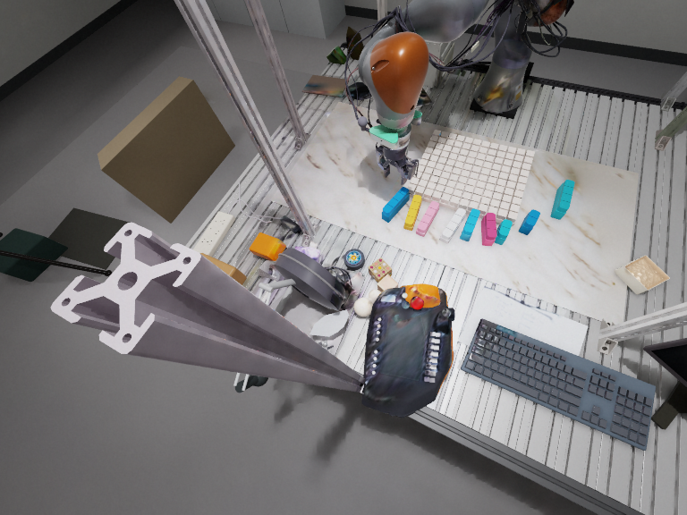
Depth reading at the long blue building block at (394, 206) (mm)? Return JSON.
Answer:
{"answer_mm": 983}
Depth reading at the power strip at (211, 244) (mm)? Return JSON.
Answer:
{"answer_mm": 1077}
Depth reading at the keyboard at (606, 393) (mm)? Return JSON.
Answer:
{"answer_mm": 676}
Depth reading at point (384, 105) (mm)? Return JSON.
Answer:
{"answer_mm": 684}
